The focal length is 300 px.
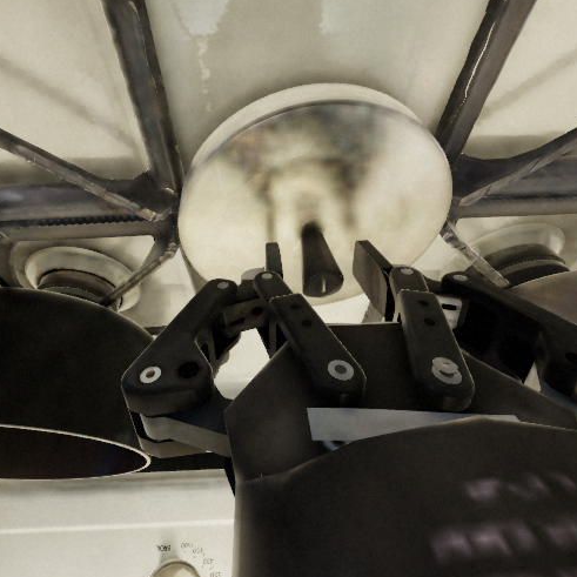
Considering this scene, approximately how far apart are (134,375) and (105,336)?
137 mm

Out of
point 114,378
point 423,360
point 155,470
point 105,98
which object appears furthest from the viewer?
point 155,470

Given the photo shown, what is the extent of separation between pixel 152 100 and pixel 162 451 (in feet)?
0.47

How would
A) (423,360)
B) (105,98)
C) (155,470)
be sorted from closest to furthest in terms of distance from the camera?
(423,360) → (105,98) → (155,470)

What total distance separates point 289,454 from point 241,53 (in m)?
0.15

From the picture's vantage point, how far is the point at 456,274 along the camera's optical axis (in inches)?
5.04

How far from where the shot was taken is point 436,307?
100 mm

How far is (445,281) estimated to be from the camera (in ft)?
0.41

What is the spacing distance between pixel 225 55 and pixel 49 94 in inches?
4.30

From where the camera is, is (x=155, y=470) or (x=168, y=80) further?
(x=155, y=470)

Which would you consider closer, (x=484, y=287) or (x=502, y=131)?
(x=484, y=287)

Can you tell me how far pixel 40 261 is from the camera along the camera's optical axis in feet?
0.77

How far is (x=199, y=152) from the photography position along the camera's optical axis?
0.14m

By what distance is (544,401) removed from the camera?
3.16 inches

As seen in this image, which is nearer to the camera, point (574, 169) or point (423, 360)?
point (423, 360)

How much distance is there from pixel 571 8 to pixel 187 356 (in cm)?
24.0

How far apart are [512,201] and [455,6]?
0.12m

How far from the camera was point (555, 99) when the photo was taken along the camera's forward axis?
0.19 metres

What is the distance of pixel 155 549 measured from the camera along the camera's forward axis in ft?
0.91

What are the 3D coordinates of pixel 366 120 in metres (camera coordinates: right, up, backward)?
(0.031, 0.071, -0.122)

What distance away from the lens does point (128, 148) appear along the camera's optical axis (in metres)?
0.17

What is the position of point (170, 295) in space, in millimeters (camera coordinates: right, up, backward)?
(-126, -6, -299)

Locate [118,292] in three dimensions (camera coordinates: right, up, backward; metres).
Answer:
(-0.123, -0.002, -0.198)
